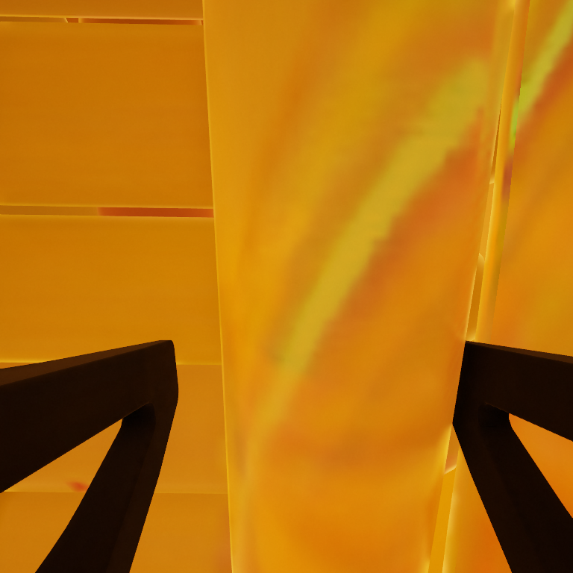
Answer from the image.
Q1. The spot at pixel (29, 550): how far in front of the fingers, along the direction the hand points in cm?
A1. 3.2 centimeters

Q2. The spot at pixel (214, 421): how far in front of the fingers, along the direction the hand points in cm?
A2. 3.4 centimeters

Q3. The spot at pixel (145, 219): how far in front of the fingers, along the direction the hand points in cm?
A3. 5.3 centimeters

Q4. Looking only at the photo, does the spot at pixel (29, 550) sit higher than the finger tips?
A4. no

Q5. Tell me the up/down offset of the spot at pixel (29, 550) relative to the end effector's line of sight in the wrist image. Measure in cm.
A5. down by 9.7 centimeters

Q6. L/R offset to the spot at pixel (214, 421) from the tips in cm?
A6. left by 3.0 centimeters

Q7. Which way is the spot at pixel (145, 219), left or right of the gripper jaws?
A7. left

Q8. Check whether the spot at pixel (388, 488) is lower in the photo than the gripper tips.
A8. yes

